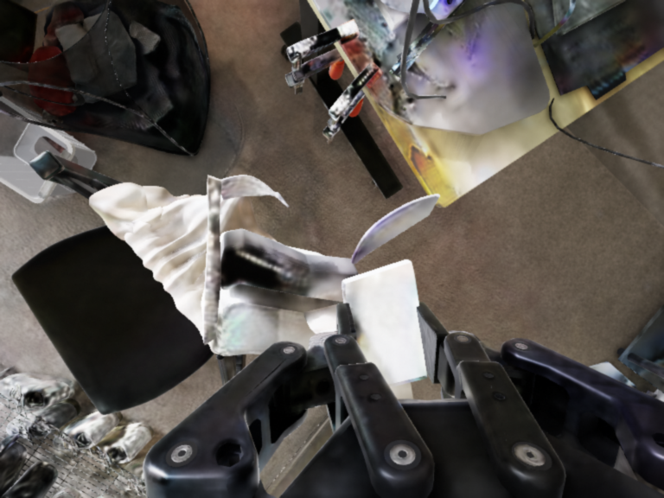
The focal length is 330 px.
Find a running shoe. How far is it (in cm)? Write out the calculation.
Pixel: (22, 387)
Endpoints: (37, 373), (37, 408)
Size in the image = 408 - 373 = 35 px
Physical size ≈ 13.8 cm
Depth = focal length × physical size / size in the image = 330 × 13.8 / 35 = 130.1 cm
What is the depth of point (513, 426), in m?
0.075
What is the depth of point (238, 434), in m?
0.079
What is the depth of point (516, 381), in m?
0.116
